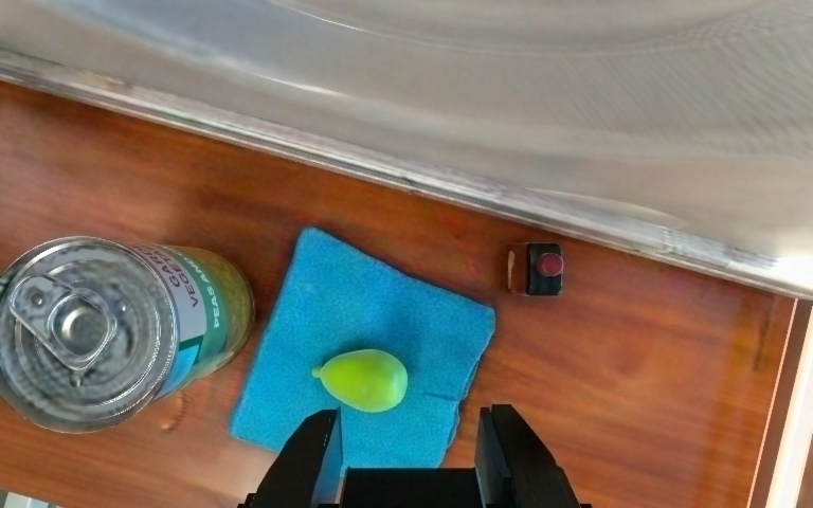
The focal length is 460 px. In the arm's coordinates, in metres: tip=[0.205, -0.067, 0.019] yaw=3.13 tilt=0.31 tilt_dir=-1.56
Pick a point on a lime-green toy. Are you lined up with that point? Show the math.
Lime-green toy: at (376, 381)
Spot straight below the gripper: (409, 389)
Offset right in the picture ≈ -0.014 m
Offset up in the picture ≈ 0.012 m
Picture right, in the arm's axes = (cos(yaw), sin(yaw)) = (cos(3.13), sin(3.13)) = (-1.000, 0.012)
Picture up, in the arm's axes = (-sin(yaw), cos(yaw)) = (-0.012, -1.000)
Move = offset right * picture right + offset up * picture up = -0.014 * (-1.000, 0.012) + 0.012 * (-0.012, -1.000) = (0.014, -0.012) m
New position = tip + move = (0.205, -0.067) + (0.014, -0.012) = (0.219, -0.079) m
Length of the move = sqrt(0.014^2 + (-0.012)^2) = 0.018 m
Lined up (within 0.02 m)? 0.018 < 0.02, so yes
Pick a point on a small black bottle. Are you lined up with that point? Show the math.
Small black bottle: at (526, 253)
Spot straight below the gripper: (409, 389)
Offset right in the picture ≈ 0.049 m
Offset up in the picture ≈ 0.067 m
Picture right, in the arm's axes = (cos(yaw), sin(yaw)) = (cos(3.13), sin(3.13)) = (-1.000, 0.012)
Picture up, in the arm's axes = (-sin(yaw), cos(yaw)) = (-0.012, -1.000)
Move = offset right * picture right + offset up * picture up = 0.049 * (-1.000, 0.012) + 0.067 * (-0.012, -1.000) = (-0.050, -0.066) m
New position = tip + move = (0.205, -0.067) + (-0.050, -0.066) = (0.155, -0.133) m
Length of the move = sqrt((-0.050)^2 + (-0.066)^2) = 0.083 m
Lined up (within 0.02 m)? 0.083 >= 0.02, so no
